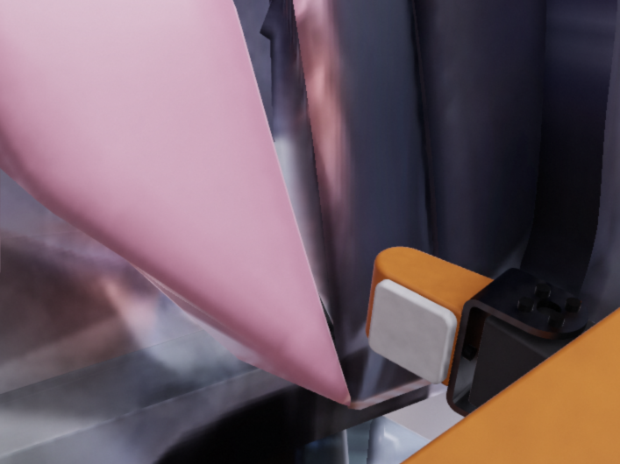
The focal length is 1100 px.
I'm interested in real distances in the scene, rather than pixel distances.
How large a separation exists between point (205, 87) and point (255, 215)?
0.114ft

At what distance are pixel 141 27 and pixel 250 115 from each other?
0.037 metres

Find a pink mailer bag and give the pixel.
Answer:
[131,128]

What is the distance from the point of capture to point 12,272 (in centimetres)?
39.5

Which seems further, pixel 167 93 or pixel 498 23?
pixel 498 23

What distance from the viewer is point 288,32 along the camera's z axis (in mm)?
305

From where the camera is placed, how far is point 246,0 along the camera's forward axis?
1.185 ft

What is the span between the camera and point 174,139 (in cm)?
25.8

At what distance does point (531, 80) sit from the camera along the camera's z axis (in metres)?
0.325

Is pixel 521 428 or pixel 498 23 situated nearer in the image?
pixel 521 428

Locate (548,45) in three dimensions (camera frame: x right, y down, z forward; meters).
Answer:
(0.069, -0.054, 0.319)

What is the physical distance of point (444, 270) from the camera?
0.942ft

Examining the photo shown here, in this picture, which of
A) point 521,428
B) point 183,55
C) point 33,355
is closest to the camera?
point 521,428

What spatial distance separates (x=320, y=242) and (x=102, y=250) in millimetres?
106

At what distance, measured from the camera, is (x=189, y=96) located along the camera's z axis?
259mm

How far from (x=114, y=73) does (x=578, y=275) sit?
0.165m

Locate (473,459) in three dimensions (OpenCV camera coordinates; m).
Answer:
(0.017, 0.024, 0.115)

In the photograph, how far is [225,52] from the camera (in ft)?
0.866
